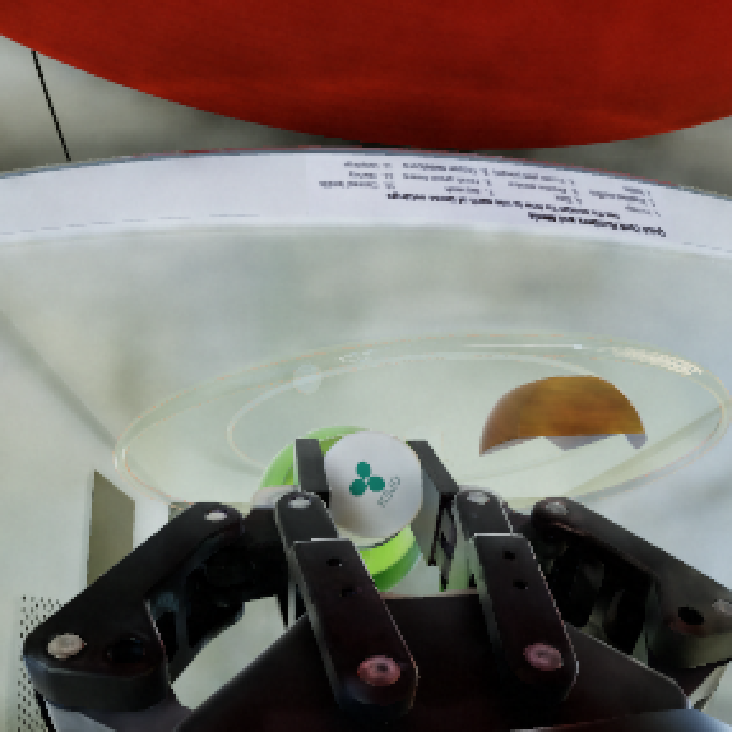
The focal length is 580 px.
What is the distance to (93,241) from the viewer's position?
0.525ft

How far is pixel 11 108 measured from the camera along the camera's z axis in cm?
16.1

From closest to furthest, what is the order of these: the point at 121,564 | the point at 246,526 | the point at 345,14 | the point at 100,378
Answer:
the point at 121,564 → the point at 246,526 → the point at 345,14 → the point at 100,378

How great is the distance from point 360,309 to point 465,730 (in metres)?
0.163

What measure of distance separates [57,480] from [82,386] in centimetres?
5.0

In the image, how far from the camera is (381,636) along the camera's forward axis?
7.7 cm

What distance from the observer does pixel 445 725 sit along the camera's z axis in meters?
0.069

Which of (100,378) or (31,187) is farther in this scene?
(100,378)

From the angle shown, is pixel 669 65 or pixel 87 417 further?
pixel 87 417

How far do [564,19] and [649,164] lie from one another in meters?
0.088

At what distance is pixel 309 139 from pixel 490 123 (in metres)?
0.066

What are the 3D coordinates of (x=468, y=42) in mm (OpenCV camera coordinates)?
(36, -101, 161)

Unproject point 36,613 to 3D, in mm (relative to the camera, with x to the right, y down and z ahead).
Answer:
(-146, 112, 212)

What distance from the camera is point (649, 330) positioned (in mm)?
238

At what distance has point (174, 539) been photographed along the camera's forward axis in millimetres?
104

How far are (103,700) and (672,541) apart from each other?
17.42 inches

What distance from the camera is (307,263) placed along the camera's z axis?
0.605ft

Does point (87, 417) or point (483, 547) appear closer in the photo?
point (483, 547)

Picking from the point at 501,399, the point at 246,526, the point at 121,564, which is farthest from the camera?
the point at 501,399

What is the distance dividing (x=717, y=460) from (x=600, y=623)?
295 mm

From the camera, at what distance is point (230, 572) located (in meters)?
0.116

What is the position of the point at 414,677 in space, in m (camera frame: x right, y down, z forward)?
(0.008, 0.042, 0.070)

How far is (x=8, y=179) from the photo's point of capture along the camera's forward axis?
0.527 ft
